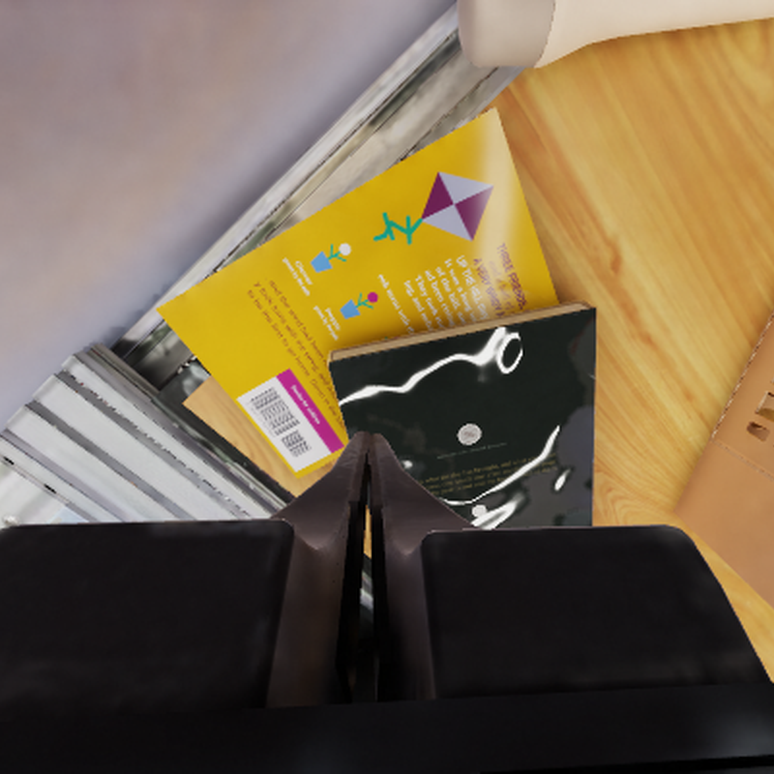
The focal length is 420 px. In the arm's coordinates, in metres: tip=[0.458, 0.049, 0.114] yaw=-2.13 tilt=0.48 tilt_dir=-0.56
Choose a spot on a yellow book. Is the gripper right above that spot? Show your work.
Yellow book: pixel (250, 316)
Where the gripper would land: (374, 345)
Gap right in the image ≈ -0.067 m
Gap up in the image ≈ 0.013 m
Image right, in the arm's axes = (cos(yaw), sin(yaw)) = (cos(-2.13), sin(-2.13)) = (-0.531, -0.848)
Image up, in the arm's axes = (-sin(yaw), cos(yaw)) = (0.848, -0.531)
Move = gap right · image right + gap up · image up = -0.067 · (-0.531, -0.848) + 0.013 · (0.848, -0.531) = (0.047, 0.050) m
New position = tip + move = (0.458, 0.049) + (0.047, 0.050) = (0.505, 0.099) m
Distance to move = √(0.047² + 0.050²) = 0.069 m
Lined up (within 0.02 m)? 0.069 ≥ 0.02, so no
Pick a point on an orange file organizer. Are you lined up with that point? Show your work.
Orange file organizer: pixel (755, 498)
Where the gripper would land: (374, 345)
Gap right in the image ≈ 0.235 m
Gap up in the image ≈ -0.089 m
Image right, in the arm's axes = (cos(yaw), sin(yaw)) = (cos(-2.13), sin(-2.13)) = (-0.531, -0.848)
Image up, in the arm's axes = (-sin(yaw), cos(yaw)) = (0.848, -0.531)
Move = gap right · image right + gap up · image up = 0.235 · (-0.531, -0.848) + (-0.089) · (0.848, -0.531) = (-0.200, -0.152) m
New position = tip + move = (0.458, 0.049) + (-0.200, -0.152) = (0.258, -0.103) m
Distance to move = √((-0.200)² + (-0.152)²) = 0.251 m
Lined up (within 0.02 m)? 0.251 ≥ 0.02, so no
